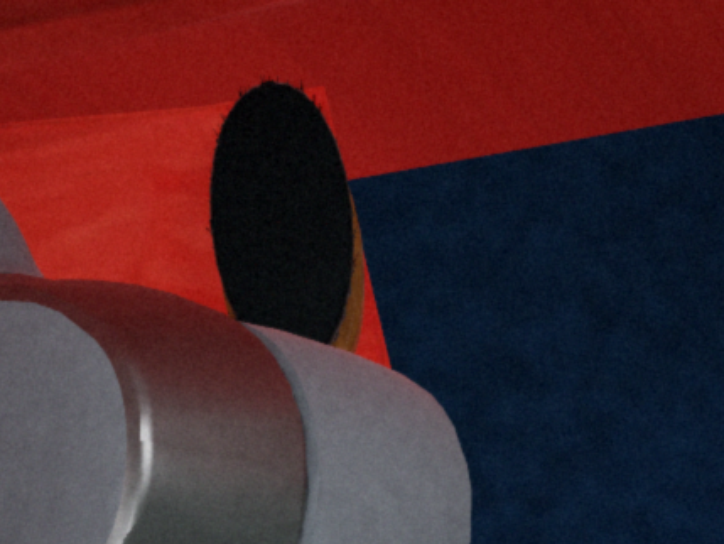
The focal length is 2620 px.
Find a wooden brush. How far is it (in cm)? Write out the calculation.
Location: (297, 230)
Opposite edges: (212, 237), (354, 206)
Apparent size = √((354 − 212)² + (237 − 206)²) = 145 px
Physical size ≈ 6.6 cm
Depth = focal length × physical size ÷ apparent size = 2620 × 6.6 ÷ 145 = 119.3 cm
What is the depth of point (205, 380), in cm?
59.5
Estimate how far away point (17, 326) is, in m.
0.613
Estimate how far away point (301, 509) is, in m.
0.600
